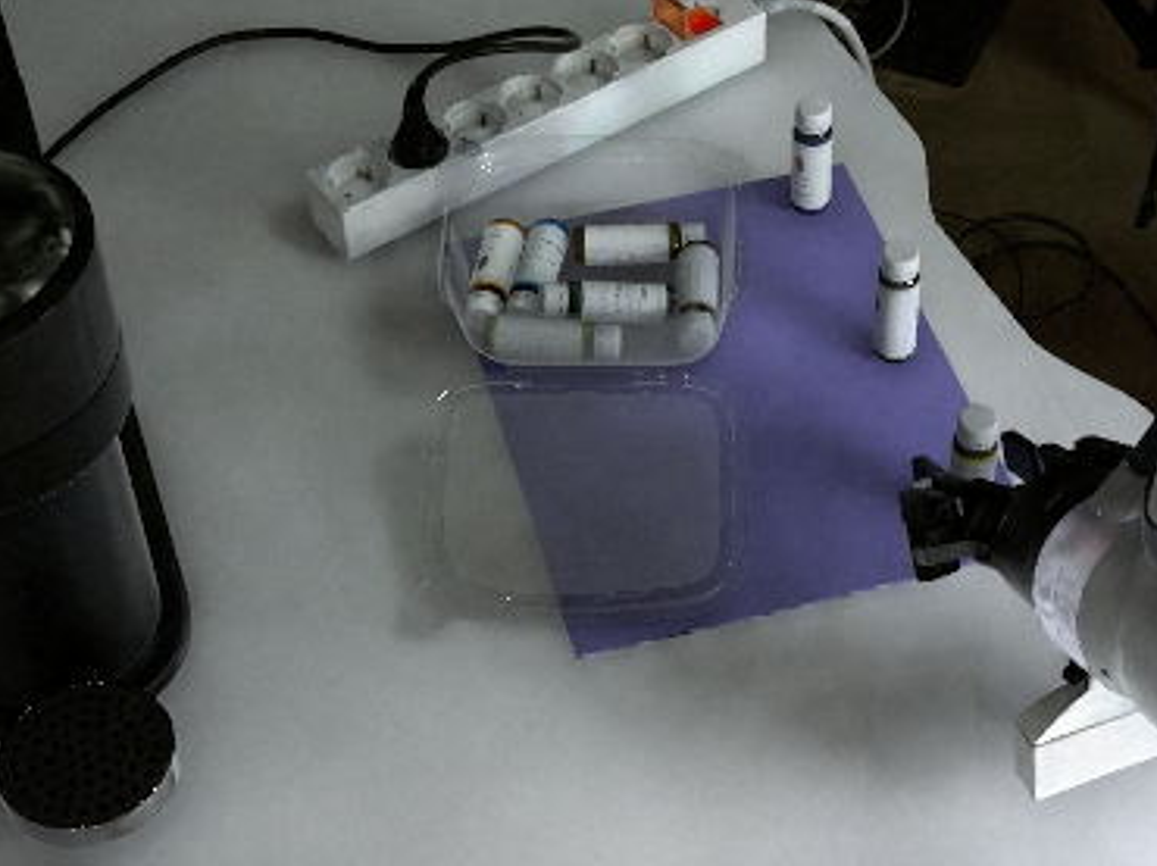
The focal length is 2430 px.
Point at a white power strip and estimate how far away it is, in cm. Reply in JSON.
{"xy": [545, 107], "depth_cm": 153.2}
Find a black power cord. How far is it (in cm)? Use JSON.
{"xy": [436, 67], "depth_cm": 143.5}
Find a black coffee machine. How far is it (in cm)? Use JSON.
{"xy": [29, 579], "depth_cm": 116.0}
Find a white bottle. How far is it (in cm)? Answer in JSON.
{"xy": [698, 264], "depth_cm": 141.4}
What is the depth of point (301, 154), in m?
1.55
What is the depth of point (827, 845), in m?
1.17
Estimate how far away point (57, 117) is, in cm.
158.5
